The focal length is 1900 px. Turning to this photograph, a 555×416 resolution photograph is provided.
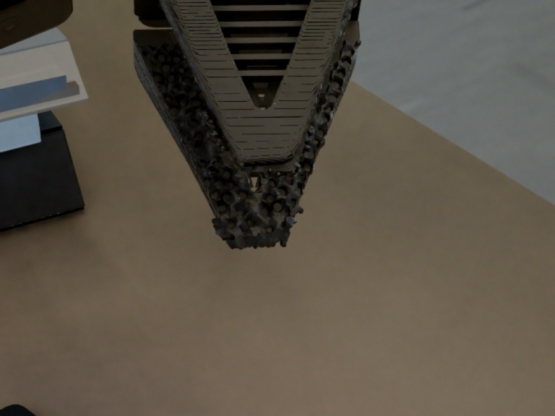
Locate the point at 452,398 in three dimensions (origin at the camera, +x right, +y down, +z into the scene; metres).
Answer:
(0.054, 0.059, 0.585)

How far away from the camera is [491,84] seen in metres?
2.121

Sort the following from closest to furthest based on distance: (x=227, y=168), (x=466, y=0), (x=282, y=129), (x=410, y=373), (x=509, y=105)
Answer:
1. (x=282, y=129)
2. (x=227, y=168)
3. (x=410, y=373)
4. (x=509, y=105)
5. (x=466, y=0)

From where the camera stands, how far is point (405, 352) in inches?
23.73

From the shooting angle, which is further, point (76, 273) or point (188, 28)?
point (76, 273)

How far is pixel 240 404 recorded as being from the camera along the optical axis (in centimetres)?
58.5

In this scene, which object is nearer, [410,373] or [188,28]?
[188,28]

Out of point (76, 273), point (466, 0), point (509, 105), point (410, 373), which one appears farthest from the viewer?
point (466, 0)

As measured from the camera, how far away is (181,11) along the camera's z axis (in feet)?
1.627

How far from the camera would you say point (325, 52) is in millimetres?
497

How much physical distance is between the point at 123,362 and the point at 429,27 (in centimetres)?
165.8

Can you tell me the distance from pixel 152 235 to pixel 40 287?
4.5 cm

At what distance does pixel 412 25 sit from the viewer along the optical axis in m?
2.229

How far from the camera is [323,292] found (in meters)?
0.629

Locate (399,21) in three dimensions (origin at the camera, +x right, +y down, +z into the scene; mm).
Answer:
(144, -220, 2237)

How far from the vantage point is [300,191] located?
0.543 m

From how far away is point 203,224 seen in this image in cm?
66.1

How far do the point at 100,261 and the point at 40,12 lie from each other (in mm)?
117

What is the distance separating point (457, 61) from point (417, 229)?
5.001 ft

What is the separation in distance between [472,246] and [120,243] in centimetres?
12.1

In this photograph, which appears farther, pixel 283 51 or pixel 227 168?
pixel 227 168

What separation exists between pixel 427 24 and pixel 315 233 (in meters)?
1.599

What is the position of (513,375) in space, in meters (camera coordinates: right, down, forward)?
(0.074, 0.052, 0.593)
